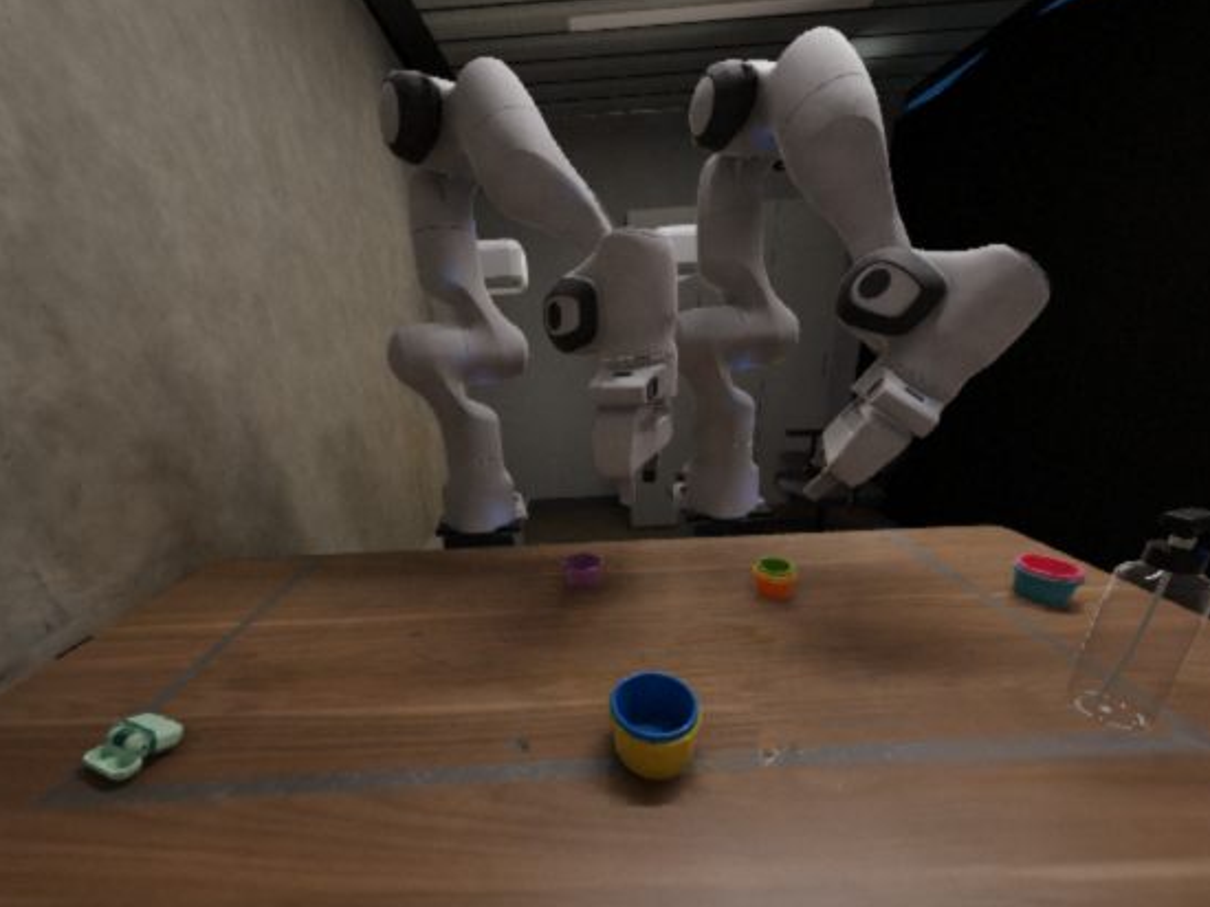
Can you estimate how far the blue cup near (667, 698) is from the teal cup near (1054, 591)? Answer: about 53.7 cm
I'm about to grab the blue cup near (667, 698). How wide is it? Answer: about 7.5 cm
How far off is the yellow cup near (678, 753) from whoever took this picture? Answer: about 37.0 cm
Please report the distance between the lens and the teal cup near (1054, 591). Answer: about 56.2 cm
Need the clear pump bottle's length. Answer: about 20.2 cm
